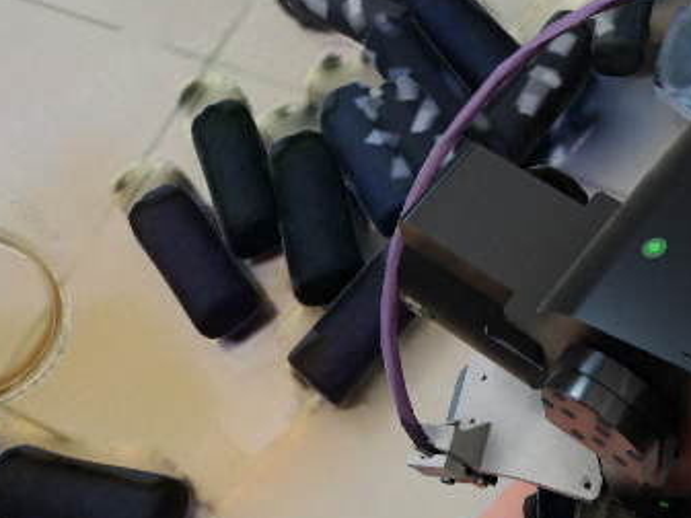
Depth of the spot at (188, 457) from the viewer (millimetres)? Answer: 884 mm
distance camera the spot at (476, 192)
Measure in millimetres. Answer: 322 mm
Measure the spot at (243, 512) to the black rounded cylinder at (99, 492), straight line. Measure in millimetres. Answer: 116 mm
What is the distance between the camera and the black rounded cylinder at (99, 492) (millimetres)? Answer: 829 mm
